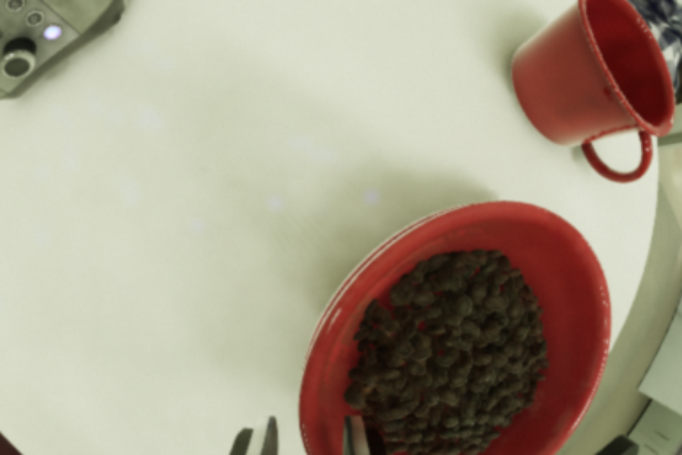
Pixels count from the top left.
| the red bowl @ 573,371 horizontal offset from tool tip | Right: 148 millimeters. |
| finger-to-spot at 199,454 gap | 130 millimeters. |
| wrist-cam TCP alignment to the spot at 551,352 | Right: 141 millimeters and up: 11 millimeters. |
